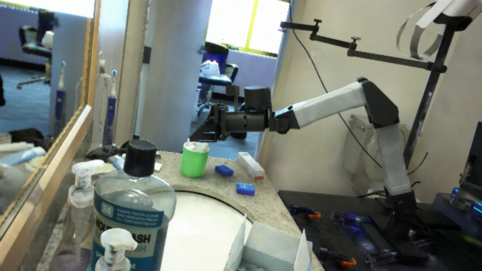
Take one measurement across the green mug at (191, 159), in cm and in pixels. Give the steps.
Physical size ≈ 7.0 cm
Endpoints: (182, 157), (206, 163)
Apparent size = √((206 − 182)² + (163 − 157)²) = 25 px
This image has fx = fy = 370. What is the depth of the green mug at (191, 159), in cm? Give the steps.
Distance from the camera = focal length × physical size / apparent size = 370 × 7.0 / 25 = 103.6 cm
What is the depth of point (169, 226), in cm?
100.4
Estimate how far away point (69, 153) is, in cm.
79.3
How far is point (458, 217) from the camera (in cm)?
124.7
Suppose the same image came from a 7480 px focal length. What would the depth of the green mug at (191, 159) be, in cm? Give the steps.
Distance from the camera = focal length × physical size / apparent size = 7480 × 7.0 / 25 = 2094.4 cm
